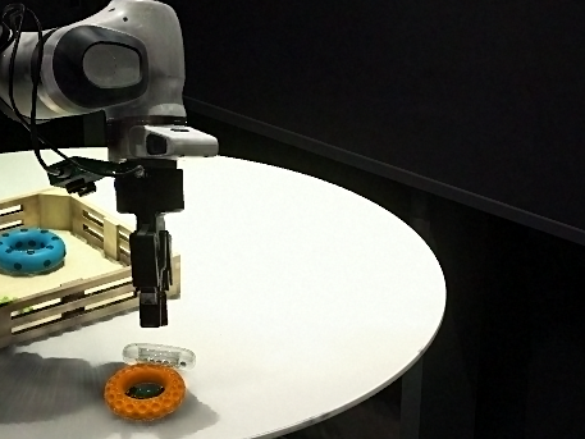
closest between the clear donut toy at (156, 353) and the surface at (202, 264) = The clear donut toy at (156, 353)
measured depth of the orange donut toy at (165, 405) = 2.0 meters
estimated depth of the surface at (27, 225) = 2.5 meters
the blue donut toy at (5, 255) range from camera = 2.3 meters
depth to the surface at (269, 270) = 2.4 meters
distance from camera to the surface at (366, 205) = 2.6 meters
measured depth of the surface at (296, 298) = 2.3 meters
